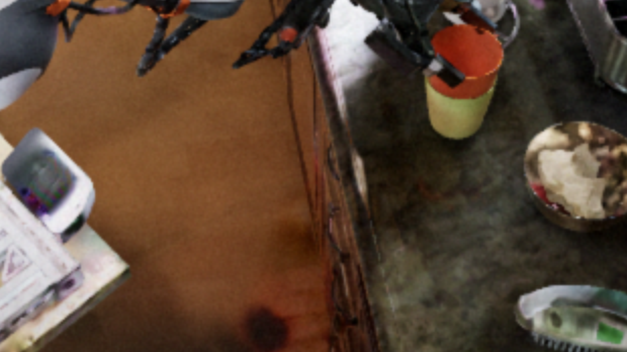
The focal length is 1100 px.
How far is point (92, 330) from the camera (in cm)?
212.4
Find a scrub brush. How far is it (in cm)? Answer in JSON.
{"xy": [569, 312], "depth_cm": 103.9}
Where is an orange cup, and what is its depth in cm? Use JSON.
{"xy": [468, 45], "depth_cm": 118.8}
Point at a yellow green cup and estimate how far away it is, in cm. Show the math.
Location: (462, 116)
Edge pixels: (429, 108), (487, 106)
Span in pixels = √((487 − 429)² + (108 − 106)²) = 58 px
Physical span ≈ 6.2 cm
Depth = focal length × physical span ÷ span in pixels = 1100 × 6.2 ÷ 58 = 117.6 cm
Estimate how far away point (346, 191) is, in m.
1.20
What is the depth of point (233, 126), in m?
2.42
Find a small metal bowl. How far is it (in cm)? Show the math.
Location: (617, 150)
Edge pixels: (540, 131), (624, 216)
Span in pixels = √((624 − 540)² + (216 − 131)²) = 120 px
Physical span ≈ 11.8 cm
Depth = focal length × physical span ÷ span in pixels = 1100 × 11.8 ÷ 120 = 108.2 cm
